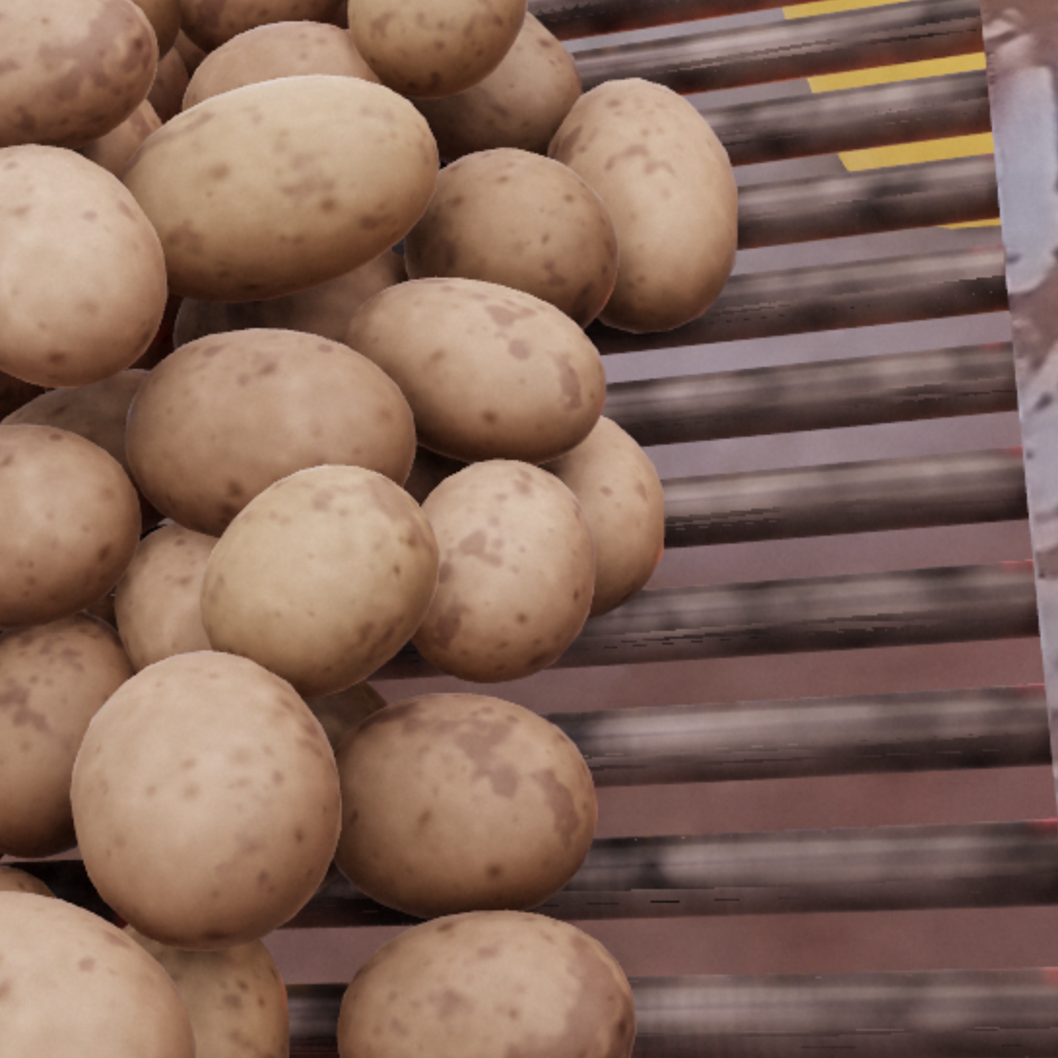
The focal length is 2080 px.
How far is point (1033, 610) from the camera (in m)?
0.473
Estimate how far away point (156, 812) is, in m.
0.390
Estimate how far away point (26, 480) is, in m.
0.453
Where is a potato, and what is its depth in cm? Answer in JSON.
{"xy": [490, 985], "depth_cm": 40.5}
